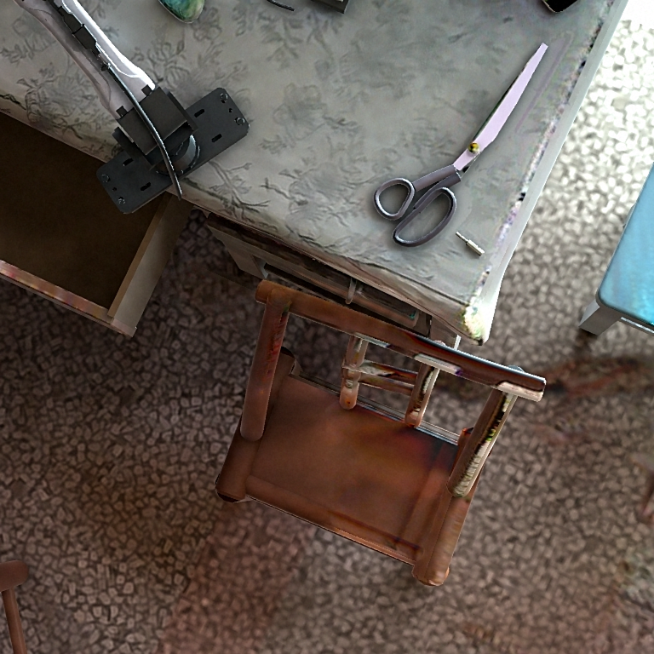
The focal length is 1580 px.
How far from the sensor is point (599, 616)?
280.6cm

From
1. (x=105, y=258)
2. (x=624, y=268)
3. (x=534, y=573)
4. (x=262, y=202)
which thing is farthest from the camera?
(x=534, y=573)

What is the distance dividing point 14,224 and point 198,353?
0.684m

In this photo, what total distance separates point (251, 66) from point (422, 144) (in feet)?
0.808

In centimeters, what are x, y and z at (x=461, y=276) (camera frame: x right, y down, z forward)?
(17.2, -6.5, 201.2)

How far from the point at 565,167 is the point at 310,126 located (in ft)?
3.182

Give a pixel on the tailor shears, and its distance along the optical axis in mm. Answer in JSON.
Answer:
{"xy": [490, 129], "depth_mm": 2018}

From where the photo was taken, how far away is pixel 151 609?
9.362ft

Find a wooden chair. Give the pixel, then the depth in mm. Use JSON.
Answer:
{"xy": [404, 482], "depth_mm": 2477}

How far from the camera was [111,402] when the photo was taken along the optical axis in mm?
2900

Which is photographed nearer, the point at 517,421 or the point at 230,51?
the point at 230,51

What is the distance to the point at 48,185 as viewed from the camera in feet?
7.497

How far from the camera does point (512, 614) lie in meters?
2.815

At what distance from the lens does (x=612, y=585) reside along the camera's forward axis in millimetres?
2811

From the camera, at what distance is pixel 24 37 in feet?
6.826

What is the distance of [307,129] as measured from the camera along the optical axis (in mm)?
2045

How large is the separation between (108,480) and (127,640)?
290mm

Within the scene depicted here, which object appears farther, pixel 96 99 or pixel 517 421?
pixel 517 421

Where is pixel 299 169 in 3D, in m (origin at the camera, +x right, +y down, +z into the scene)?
(-0.036, -0.204, 2.039)
